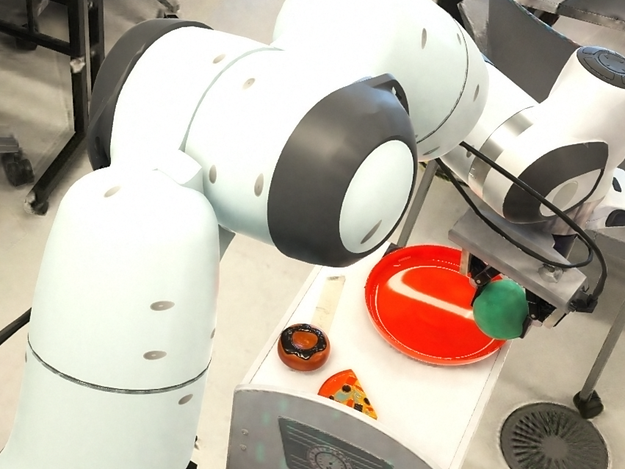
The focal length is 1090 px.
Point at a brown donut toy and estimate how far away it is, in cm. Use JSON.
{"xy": [302, 342], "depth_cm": 123.9}
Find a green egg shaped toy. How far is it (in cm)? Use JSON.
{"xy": [507, 297], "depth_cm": 118.8}
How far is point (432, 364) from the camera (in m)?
1.262
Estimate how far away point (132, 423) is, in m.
0.620
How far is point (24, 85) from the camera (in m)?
2.835
